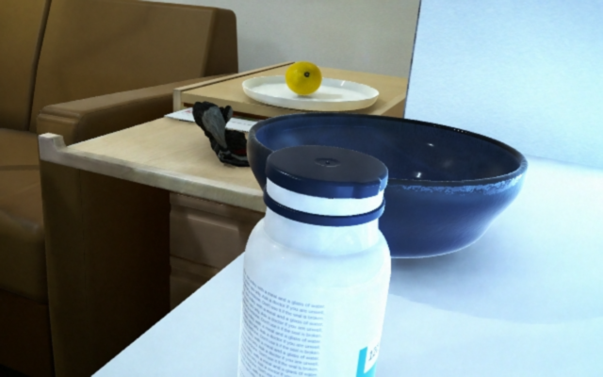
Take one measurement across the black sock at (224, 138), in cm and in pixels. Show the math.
Actual span: about 10.0 cm
Edges: (206, 101), (239, 166)
Span in pixels = sqrt((239 - 206)^2 + (166 - 101)^2) = 73 px
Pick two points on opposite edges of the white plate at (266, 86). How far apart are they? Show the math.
Actual span: about 26.0 cm
Edges: (244, 90), (377, 97)
Span in pixels = sqrt((377 - 244)^2 + (97 - 90)^2) = 133 px
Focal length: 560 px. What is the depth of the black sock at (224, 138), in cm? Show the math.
Depth = focal length * actual span / span in pixels = 560 * 10.0 / 73 = 76.7 cm
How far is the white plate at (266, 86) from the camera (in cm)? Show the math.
Depth = focal length * actual span / span in pixels = 560 * 26.0 / 133 = 109.5 cm
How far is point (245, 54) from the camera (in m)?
1.785
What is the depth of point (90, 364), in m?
1.142
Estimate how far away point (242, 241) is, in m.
1.079
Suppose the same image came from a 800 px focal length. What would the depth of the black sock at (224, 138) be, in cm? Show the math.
Depth = focal length * actual span / span in pixels = 800 * 10.0 / 73 = 109.6 cm
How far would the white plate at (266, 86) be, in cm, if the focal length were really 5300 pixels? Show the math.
Depth = focal length * actual span / span in pixels = 5300 * 26.0 / 133 = 1036.1 cm
